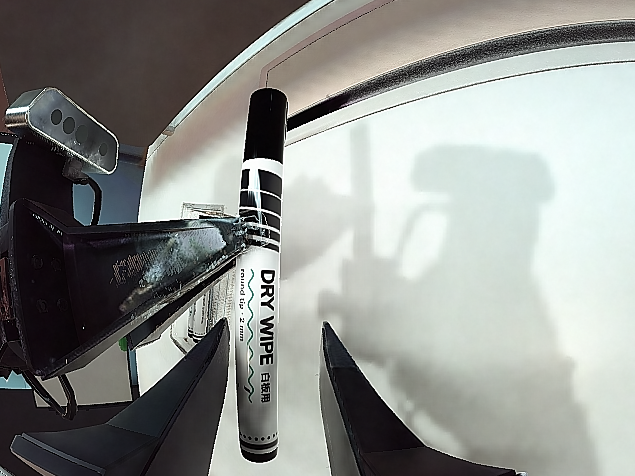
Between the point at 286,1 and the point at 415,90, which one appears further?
the point at 286,1

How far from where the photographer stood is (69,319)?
7.5 cm

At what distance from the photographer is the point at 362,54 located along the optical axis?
0.191m

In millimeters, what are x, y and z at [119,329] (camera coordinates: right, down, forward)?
(-61, 28, 72)

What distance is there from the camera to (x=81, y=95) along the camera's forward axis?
0.305 m

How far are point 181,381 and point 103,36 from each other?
36.7 cm

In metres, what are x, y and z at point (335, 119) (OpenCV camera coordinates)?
(0.014, -0.088, 0.203)

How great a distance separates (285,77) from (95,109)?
1.173ft

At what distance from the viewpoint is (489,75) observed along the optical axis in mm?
127

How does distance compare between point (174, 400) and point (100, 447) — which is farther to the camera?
point (174, 400)

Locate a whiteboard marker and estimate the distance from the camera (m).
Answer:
[253,416], 0.085 m

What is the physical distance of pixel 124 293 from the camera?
8.3 centimetres

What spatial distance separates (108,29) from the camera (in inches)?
7.95

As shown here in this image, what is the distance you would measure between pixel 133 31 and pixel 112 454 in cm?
36.5

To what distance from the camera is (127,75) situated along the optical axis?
29.2 cm

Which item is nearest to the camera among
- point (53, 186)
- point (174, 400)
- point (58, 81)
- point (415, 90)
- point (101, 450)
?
point (101, 450)

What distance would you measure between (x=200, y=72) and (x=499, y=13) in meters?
0.341

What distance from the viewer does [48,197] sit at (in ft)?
0.347
